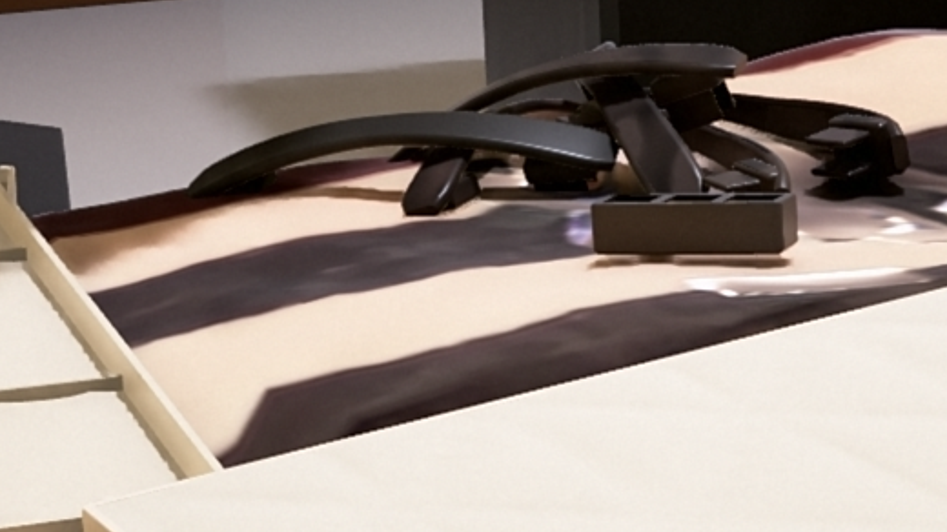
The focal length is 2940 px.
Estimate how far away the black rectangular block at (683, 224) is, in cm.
64.2
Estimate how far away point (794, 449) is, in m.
0.492
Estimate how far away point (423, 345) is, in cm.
58.7
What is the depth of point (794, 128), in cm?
76.4
